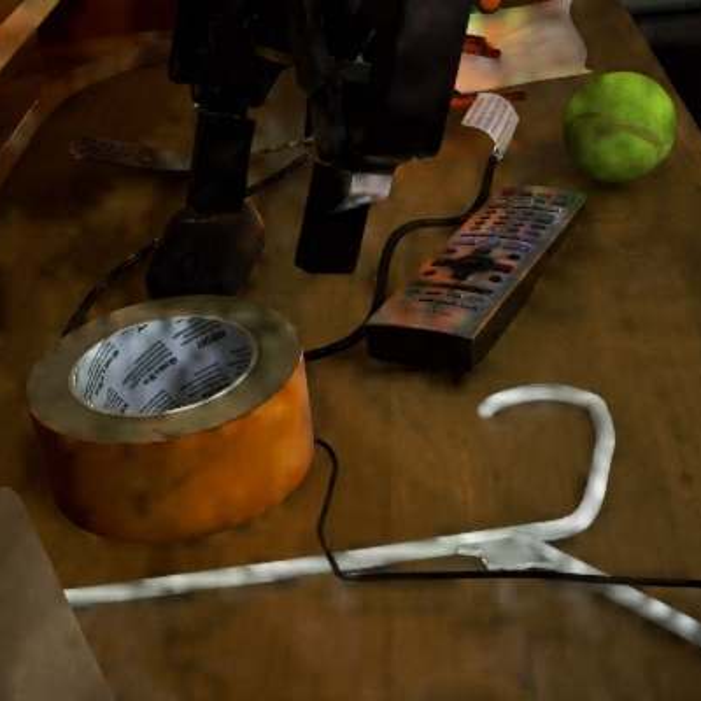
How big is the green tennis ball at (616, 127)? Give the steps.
Physical size ≈ 6.1 cm
Opposite edges: (562, 127), (676, 127)
Apparent size = 676 − 562 = 114 px
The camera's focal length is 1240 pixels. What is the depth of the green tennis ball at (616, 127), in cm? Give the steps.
Distance = focal length × physical size / apparent size = 1240 × 6.1 / 114 = 66.4 cm
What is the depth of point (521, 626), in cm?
41.9
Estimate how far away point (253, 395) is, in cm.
48.0
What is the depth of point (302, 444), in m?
0.505
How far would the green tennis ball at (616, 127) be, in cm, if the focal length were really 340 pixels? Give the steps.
Distance = focal length × physical size / apparent size = 340 × 6.1 / 114 = 18.2 cm
